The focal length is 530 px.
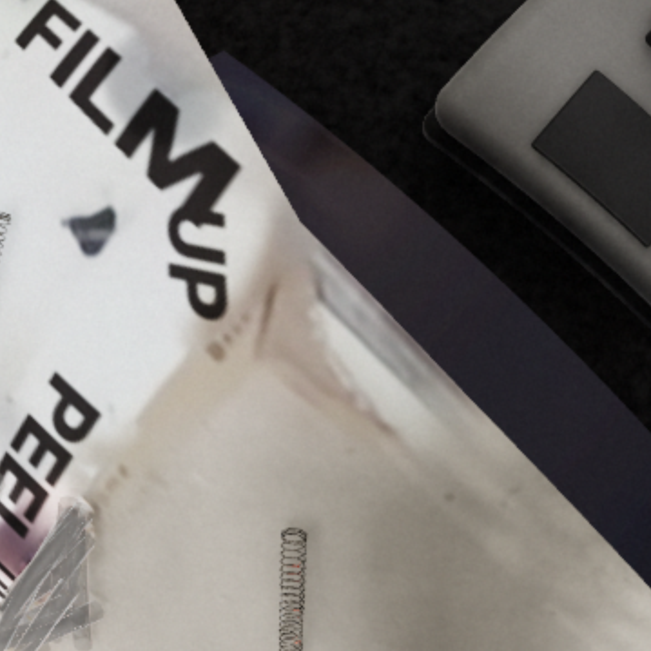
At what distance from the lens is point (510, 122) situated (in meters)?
0.60

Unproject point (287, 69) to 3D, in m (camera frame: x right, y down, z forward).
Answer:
(-0.080, -0.444, 0.846)

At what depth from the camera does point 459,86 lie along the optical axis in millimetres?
609

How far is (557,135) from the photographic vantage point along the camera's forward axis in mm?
580

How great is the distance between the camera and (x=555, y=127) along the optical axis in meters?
0.58

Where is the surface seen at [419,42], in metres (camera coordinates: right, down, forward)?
(0.140, -0.487, 0.803)

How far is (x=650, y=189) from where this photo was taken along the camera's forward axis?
56.1 centimetres

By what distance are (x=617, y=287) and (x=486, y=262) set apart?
0.21m

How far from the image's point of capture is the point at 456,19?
78.8 centimetres

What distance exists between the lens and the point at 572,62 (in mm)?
575

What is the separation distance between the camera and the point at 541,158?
1.946 ft

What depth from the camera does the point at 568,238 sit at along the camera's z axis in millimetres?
678

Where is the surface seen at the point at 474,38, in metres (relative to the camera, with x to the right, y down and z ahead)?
(0.229, -0.498, 0.785)
